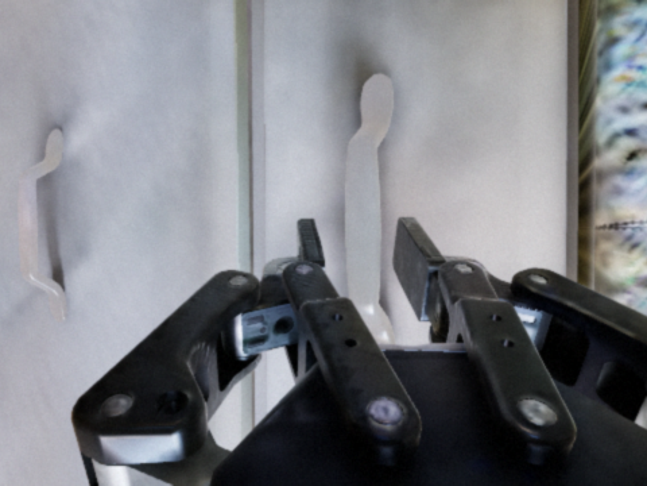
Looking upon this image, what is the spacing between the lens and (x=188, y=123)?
239 millimetres

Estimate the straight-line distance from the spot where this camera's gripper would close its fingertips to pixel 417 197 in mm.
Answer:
35

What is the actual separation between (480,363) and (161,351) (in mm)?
64

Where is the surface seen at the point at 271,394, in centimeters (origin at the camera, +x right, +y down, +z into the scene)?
(-2.6, 7.5, 22.1)

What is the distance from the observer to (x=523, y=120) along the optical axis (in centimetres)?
17.3

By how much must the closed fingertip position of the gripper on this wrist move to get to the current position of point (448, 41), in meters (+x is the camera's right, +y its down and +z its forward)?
(0.037, -0.079, 0.009)

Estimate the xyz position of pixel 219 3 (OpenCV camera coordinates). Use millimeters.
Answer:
(-55, -126, 232)

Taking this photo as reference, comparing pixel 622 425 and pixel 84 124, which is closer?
pixel 622 425

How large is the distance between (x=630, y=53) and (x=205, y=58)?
7.17 inches

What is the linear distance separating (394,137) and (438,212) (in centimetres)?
3.7

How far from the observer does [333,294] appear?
0.114 m

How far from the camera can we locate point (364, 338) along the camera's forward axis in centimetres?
9.2

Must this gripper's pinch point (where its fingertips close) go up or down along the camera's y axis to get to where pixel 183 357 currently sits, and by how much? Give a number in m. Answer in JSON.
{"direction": "down", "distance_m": 0.025}

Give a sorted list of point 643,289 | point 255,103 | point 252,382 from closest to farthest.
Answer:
1. point 643,289
2. point 255,103
3. point 252,382

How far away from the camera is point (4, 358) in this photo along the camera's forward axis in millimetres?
315

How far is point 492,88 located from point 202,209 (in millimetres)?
147

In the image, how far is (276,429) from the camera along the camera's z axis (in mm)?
79

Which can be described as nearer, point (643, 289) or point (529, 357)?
point (529, 357)

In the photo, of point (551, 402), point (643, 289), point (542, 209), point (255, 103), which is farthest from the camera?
point (255, 103)

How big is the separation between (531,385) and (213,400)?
70 millimetres

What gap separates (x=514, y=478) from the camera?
0.073 m

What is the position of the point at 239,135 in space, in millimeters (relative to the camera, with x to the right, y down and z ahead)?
(-45, -57, 236)

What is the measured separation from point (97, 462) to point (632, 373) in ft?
0.404

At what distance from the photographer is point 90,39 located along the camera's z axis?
269mm

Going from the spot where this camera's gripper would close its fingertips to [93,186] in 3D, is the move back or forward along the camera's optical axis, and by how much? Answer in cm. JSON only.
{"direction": "forward", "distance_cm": 9.6}

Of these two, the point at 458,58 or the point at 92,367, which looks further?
the point at 92,367

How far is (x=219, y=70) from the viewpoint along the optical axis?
0.764 ft
